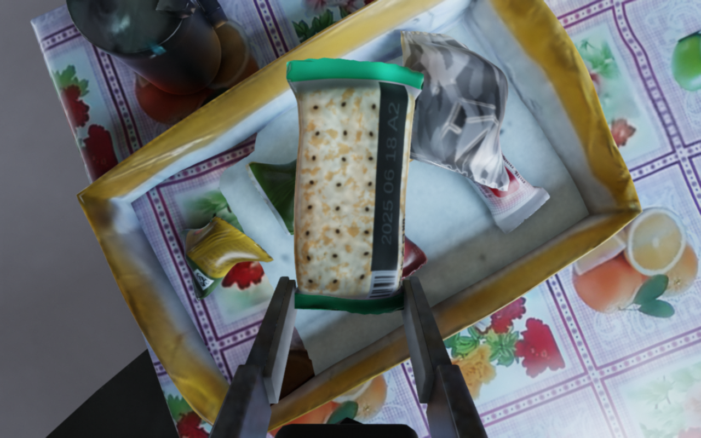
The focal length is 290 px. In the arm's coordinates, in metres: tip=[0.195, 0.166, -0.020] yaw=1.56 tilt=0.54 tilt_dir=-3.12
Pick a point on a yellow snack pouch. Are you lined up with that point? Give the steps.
Yellow snack pouch: at (214, 243)
Where the gripper would land: (351, 269)
Offset right in the picture: about -0.089 m
Offset up in the picture: about 0.021 m
Picture right, in the arm's axes = (cos(yaw), sin(yaw)) = (cos(1.56), sin(1.56)) = (0.011, 1.000)
Picture up, in the arm's axes = (-sin(yaw), cos(yaw)) = (-1.000, 0.011)
Move = offset right * picture right + offset up * picture up = -0.089 * (0.011, 1.000) + 0.021 * (-1.000, 0.011) = (-0.022, -0.089) m
New position = tip + move = (0.195, 0.166) + (-0.022, -0.089) = (0.173, 0.077) m
Length of the move = sqrt((-0.022)^2 + (-0.089)^2) = 0.092 m
Lined up (within 0.02 m)? 0.092 >= 0.02, so no
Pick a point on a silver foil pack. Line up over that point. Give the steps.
Silver foil pack: at (467, 120)
Where the gripper would land: (351, 269)
Offset right in the picture: about 0.070 m
Offset up in the picture: about 0.096 m
Picture right, in the arm's axes = (cos(yaw), sin(yaw)) = (cos(1.56), sin(1.56)) = (0.011, 1.000)
Picture up, in the arm's axes = (-sin(yaw), cos(yaw)) = (-1.000, 0.011)
Move = offset right * picture right + offset up * picture up = 0.070 * (0.011, 1.000) + 0.096 * (-1.000, 0.011) = (-0.095, 0.071) m
New position = tip + move = (0.195, 0.166) + (-0.095, 0.071) = (0.100, 0.237) m
Length of the move = sqrt((-0.095)^2 + 0.071^2) = 0.119 m
Lined up before the move (within 0.02 m)? 0.119 >= 0.02, so no
